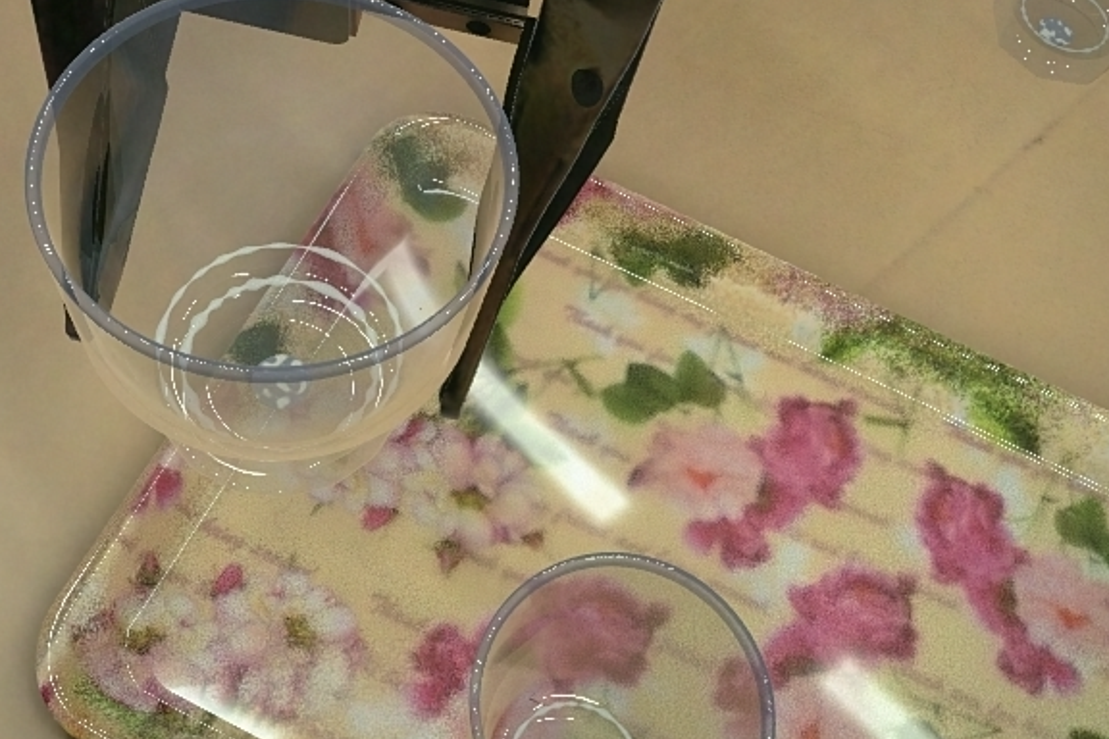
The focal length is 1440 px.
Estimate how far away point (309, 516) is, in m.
0.38
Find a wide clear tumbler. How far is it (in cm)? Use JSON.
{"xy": [272, 204], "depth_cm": 31.6}
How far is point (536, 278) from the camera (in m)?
0.43
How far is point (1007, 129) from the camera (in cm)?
50.1
